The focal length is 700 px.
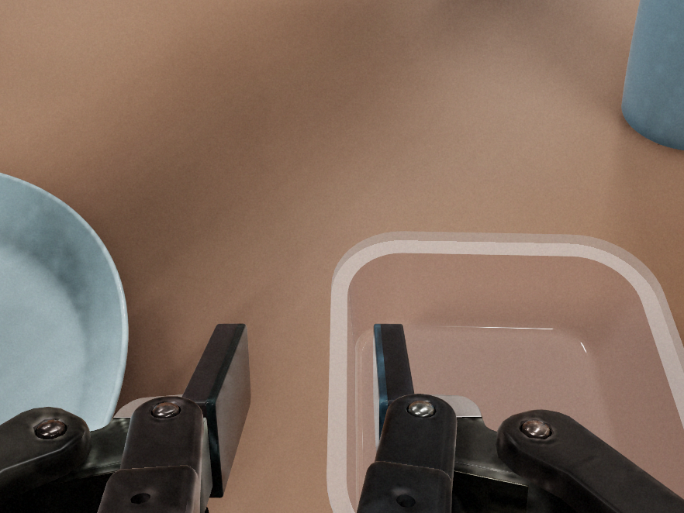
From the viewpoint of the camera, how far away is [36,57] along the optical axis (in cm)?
35.6

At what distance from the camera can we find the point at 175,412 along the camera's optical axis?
0.119 metres

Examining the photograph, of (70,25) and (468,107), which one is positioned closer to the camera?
(468,107)

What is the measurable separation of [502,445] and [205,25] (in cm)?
32.3

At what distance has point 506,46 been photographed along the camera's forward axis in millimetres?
369

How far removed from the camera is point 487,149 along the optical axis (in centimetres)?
31.7

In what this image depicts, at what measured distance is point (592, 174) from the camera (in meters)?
0.308

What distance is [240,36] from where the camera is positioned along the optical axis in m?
0.371

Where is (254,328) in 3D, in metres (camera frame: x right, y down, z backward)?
(-0.031, 0.026, -0.253)

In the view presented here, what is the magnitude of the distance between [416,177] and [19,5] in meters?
0.250

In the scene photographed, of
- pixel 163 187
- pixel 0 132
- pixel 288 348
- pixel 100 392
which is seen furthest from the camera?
pixel 0 132

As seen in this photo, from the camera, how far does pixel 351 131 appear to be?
1.061 ft

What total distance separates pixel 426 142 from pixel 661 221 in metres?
0.104

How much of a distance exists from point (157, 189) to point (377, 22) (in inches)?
6.45

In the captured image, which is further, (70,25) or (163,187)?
(70,25)

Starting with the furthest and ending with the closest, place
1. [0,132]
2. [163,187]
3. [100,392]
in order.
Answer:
[0,132] > [163,187] > [100,392]

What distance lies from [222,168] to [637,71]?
18.6 cm

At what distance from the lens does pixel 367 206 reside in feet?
0.961

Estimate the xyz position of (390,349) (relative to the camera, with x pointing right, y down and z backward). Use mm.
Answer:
(10, 20, -149)

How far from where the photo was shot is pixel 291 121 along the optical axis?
0.327 metres

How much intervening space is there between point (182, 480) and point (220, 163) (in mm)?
226

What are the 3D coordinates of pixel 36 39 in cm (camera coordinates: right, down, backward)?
(-16.0, -11.4, -36.6)

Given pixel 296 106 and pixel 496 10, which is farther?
pixel 496 10
